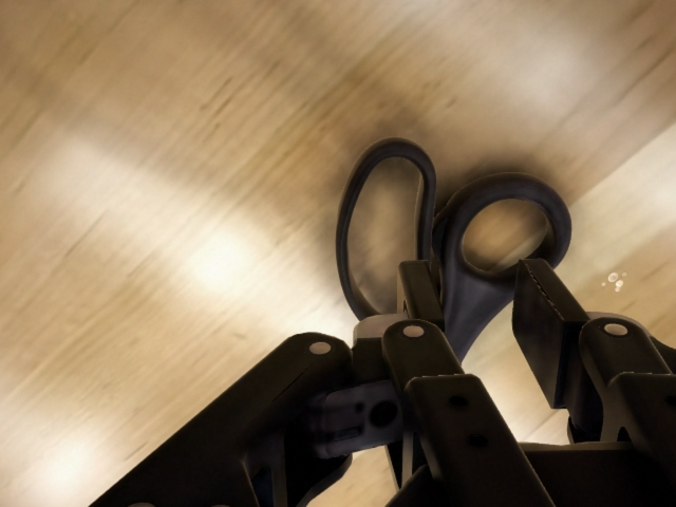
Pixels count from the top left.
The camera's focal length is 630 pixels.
### Check: the scissors at (465,293) nearer than 20 inches to camera?
(A) Yes
(B) No
(A)

### Can you tell how far point (69,415) is from the camera?
(A) 9.1 inches
(B) 5.1 inches
(A)

### depth of point (469,99)
(A) 3.2 inches
(B) 4.9 inches
(C) 2.1 inches
(D) 7.4 inches
(D)

### Compute the depth of point (353,113) in camera coordinates.
(A) 5.0 inches
(B) 7.4 inches
(B)

